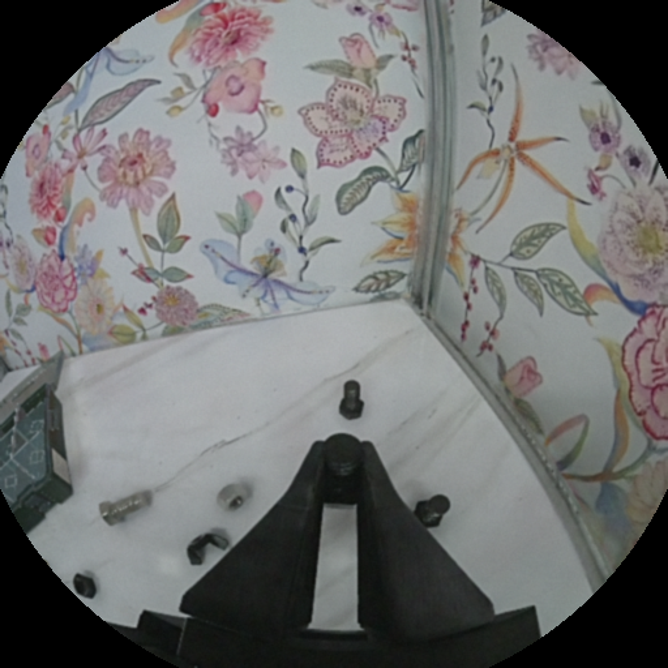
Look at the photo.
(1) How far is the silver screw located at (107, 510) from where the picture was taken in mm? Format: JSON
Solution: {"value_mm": 121}
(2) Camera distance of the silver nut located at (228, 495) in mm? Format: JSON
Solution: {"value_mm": 156}
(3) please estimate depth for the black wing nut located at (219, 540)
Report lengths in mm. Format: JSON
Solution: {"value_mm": 136}
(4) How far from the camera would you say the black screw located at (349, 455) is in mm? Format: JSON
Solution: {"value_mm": 80}
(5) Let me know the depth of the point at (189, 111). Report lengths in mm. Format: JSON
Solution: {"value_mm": 221}
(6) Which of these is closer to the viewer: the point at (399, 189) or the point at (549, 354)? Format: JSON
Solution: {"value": "point at (549, 354)"}
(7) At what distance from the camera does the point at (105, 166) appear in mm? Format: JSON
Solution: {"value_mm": 219}
